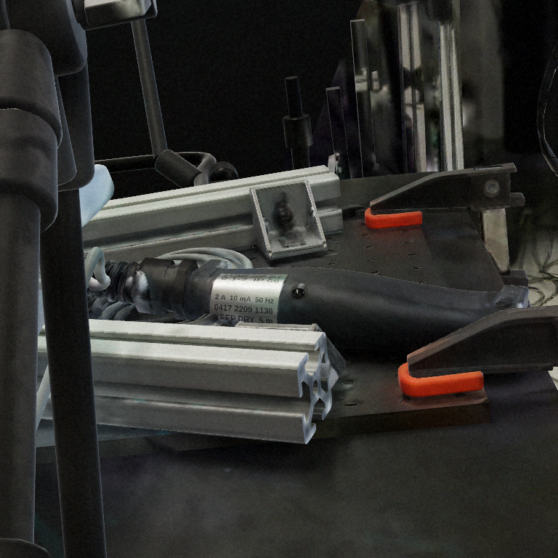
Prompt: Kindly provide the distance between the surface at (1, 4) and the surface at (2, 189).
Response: I'd say 6.0 cm.

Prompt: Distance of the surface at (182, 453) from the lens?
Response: 52.5 cm, roughly.

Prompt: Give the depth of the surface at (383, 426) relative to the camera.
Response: I'd estimate 52.3 cm.

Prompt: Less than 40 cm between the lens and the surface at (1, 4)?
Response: Yes.

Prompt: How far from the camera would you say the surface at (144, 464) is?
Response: Maybe 51.9 cm.

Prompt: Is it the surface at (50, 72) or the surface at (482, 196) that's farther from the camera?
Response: It's the surface at (482, 196).

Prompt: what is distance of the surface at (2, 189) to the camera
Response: Around 24.7 cm.

